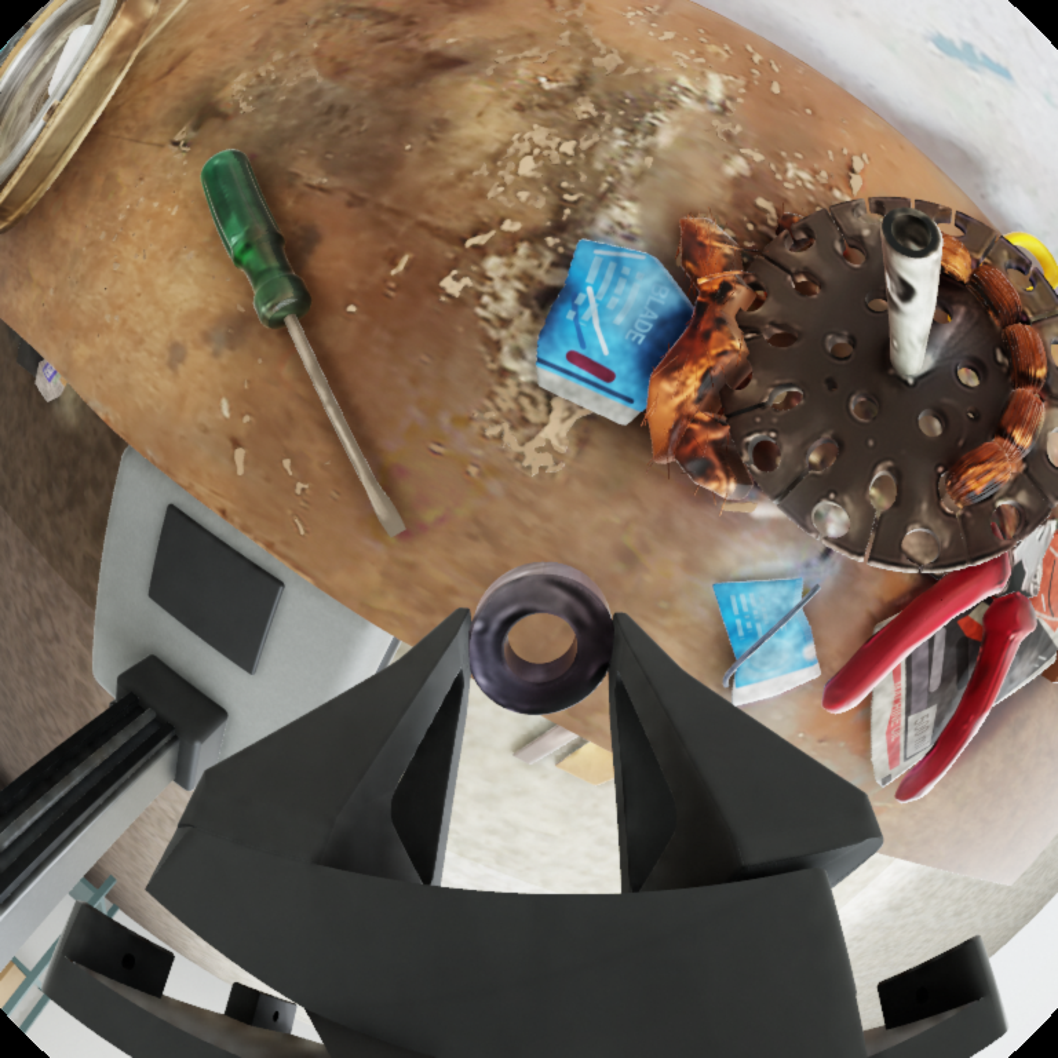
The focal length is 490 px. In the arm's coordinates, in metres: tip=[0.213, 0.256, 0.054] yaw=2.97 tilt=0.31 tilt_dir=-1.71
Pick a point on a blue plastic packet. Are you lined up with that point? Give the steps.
Blue plastic packet: pixel (787, 660)
Going straight down, the gripper lands at: (546, 547)
Offset right in the image ≈ 0.107 m
Offset up in the image ≈ -0.046 m
Image right, in the arm's axes = (cos(yaw), sin(yaw)) = (cos(2.97), sin(2.97)) = (-0.985, 0.171)
Image up, in the arm's axes = (-sin(yaw), cos(yaw)) = (-0.171, -0.985)
Move = offset right × image right + offset up × image up = 0.107 × (-0.985, 0.171) + (-0.046) × (-0.171, -0.985) = (-0.098, 0.064) m
Goal = tip + move = (0.213, 0.256) + (-0.098, 0.064) = (0.115, 0.320) m
Distance to move = √((-0.098)² + 0.064²) = 0.117 m
Lined up (within 0.02 m)? 0.117 ≥ 0.02, so no
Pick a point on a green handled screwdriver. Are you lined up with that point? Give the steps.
Green handled screwdriver: pixel (240, 197)
Going straight down, the gripper lands at: (546, 547)
Offset right in the image ≈ -0.130 m
Offset up in the image ≈ 0.150 m
Image right, in the arm's axes = (cos(yaw), sin(yaw)) = (cos(2.97), sin(2.97)) = (-0.985, 0.171)
Image up, in the arm's axes = (-sin(yaw), cos(yaw)) = (-0.171, -0.985)
Move = offset right × image right + offset up × image up = -0.130 × (-0.985, 0.171) + 0.150 × (-0.171, -0.985) = (0.102, -0.170) m
Goal = tip + move = (0.213, 0.256) + (0.102, -0.170) = (0.315, 0.086) m
Distance to move = √(0.102² + (-0.170)²) = 0.198 m
Lined up (within 0.02 m)? 0.198 ≥ 0.02, so no
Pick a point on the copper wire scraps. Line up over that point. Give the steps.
Copper wire scraps: pixel (707, 357)
Going straight down, the gripper lands at: (546, 547)
Offset right in the image ≈ 0.054 m
Offset up in the image ≈ 0.074 m
Image right, in the arm's axes = (cos(yaw), sin(yaw)) = (cos(2.97), sin(2.97)) = (-0.985, 0.171)
Image up, in the arm's axes = (-sin(yaw), cos(yaw)) = (-0.171, -0.985)
Move = offset right × image right + offset up × image up = 0.054 × (-0.985, 0.171) + 0.074 × (-0.171, -0.985) = (-0.066, -0.064) m
Goal = tip + move = (0.213, 0.256) + (-0.066, -0.064) = (0.147, 0.192) m
Distance to move = √((-0.066)² + (-0.064)²) = 0.092 m
Lined up already (within 0.02 m)? 0.092 ≥ 0.02, so no
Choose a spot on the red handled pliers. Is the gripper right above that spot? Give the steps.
Red handled pliers: pixel (874, 664)
Going straight down, the gripper lands at: (546, 547)
Offset right in the image ≈ 0.144 m
Offset up in the image ≈ -0.042 m
Image right, in the arm's axes = (cos(yaw), sin(yaw)) = (cos(2.97), sin(2.97)) = (-0.985, 0.171)
Image up, in the arm's axes = (-sin(yaw), cos(yaw)) = (-0.171, -0.985)
Move = offset right × image right + offset up × image up = 0.144 × (-0.985, 0.171) + (-0.042) × (-0.171, -0.985) = (-0.135, 0.066) m
Goal = tip + move = (0.213, 0.256) + (-0.135, 0.066) = (0.078, 0.322) m
Distance to move = √((-0.135)² + 0.066²) = 0.150 m
Lined up (within 0.02 m)? 0.150 ≥ 0.02, so no
